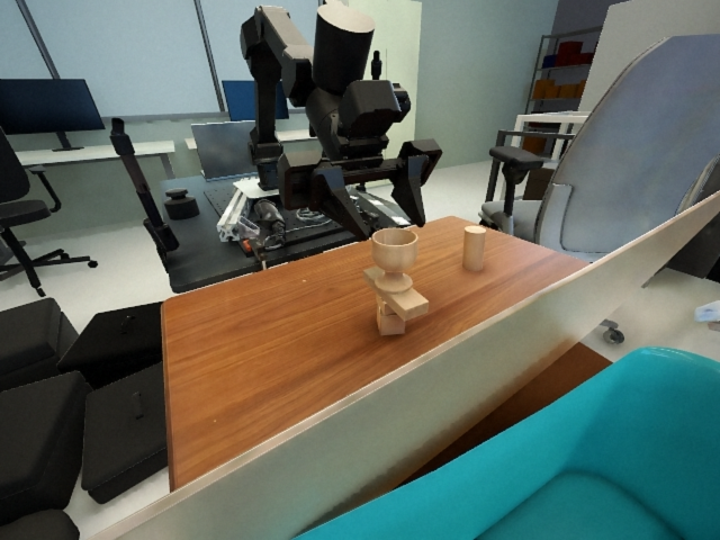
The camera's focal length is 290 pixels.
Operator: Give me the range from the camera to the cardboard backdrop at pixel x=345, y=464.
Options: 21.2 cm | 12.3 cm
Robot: 12.3 cm
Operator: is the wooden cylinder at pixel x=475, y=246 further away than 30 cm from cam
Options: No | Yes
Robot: Yes
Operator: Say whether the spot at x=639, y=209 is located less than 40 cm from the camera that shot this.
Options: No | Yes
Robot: No
